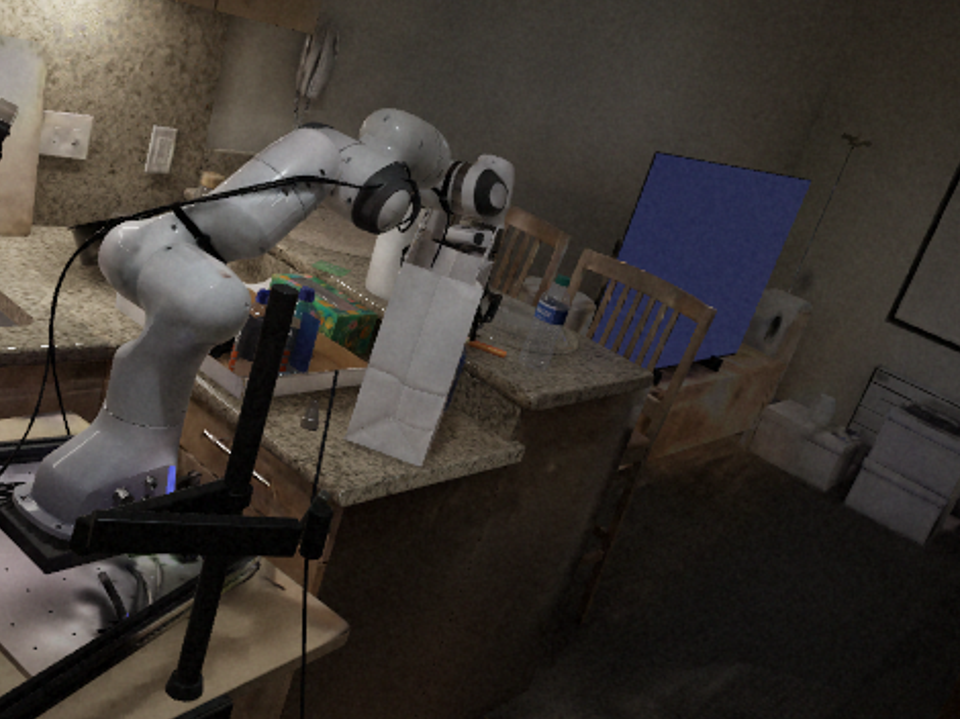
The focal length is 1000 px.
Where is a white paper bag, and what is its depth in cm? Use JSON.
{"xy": [419, 382], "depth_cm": 171.1}
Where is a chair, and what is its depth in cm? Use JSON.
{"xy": [654, 284], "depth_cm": 288.3}
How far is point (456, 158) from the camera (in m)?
3.299
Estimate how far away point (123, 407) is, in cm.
134.1
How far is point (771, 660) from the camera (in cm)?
322.7
